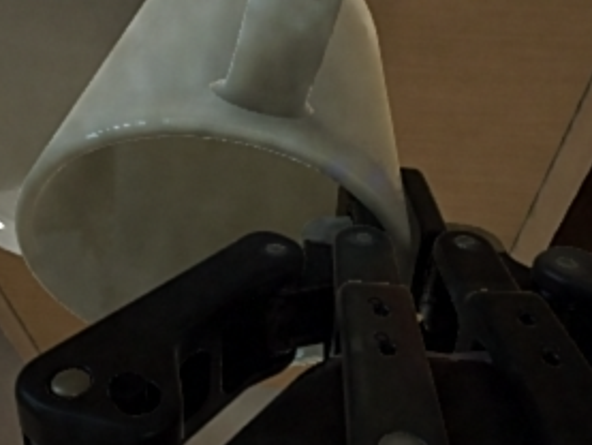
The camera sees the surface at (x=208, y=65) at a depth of 124 mm.
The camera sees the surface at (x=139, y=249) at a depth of 186 mm.
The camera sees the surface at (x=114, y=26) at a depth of 264 mm.
